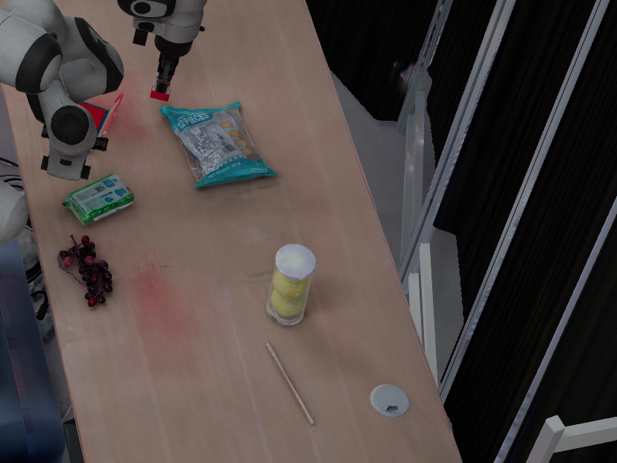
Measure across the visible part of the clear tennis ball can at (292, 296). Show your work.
Physical size ≈ 7.4 cm
Edge pixels: (269, 291), (306, 299)
Size in the image = √((306 − 269)² + (299 − 291)²) = 38 px
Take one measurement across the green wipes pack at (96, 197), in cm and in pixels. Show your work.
Physical size ≈ 7.3 cm
Edge pixels: (90, 183), (105, 216)
Size in the image = √((105 − 90)² + (216 − 183)²) = 36 px
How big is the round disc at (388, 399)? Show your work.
Physical size ≈ 7.6 cm
Edge pixels: (371, 391), (408, 409)
Size in the image = √((408 − 371)² + (409 − 391)²) = 41 px
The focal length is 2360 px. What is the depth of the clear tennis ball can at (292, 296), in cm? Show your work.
Distance = focal length × physical size / size in the image = 2360 × 7.4 / 38 = 459.6 cm
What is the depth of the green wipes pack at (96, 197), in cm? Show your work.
Distance = focal length × physical size / size in the image = 2360 × 7.3 / 36 = 478.6 cm
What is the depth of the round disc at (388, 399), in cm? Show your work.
Distance = focal length × physical size / size in the image = 2360 × 7.6 / 41 = 437.5 cm
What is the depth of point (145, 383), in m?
4.37
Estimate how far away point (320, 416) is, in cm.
439.5
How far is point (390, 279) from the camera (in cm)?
464.2
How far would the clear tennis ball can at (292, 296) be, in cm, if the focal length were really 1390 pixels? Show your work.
Distance = focal length × physical size / size in the image = 1390 × 7.4 / 38 = 270.7 cm
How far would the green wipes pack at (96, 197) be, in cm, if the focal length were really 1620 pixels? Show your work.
Distance = focal length × physical size / size in the image = 1620 × 7.3 / 36 = 328.5 cm
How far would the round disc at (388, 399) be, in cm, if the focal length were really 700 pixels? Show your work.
Distance = focal length × physical size / size in the image = 700 × 7.6 / 41 = 129.8 cm
